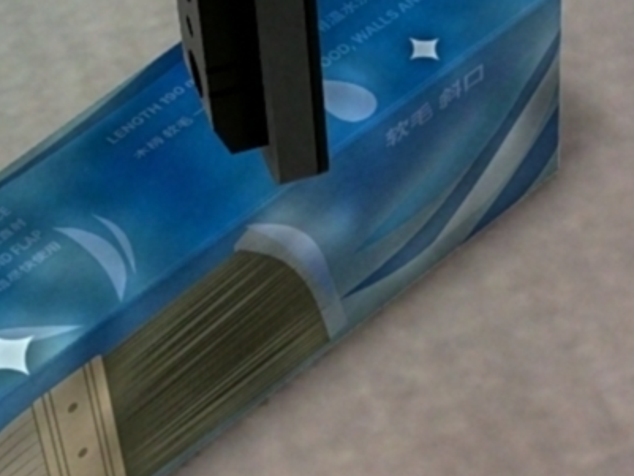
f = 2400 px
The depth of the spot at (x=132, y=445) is 45.8 cm.
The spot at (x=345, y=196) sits 46.5 cm from the camera.
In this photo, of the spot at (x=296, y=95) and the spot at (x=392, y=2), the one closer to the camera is the spot at (x=296, y=95).
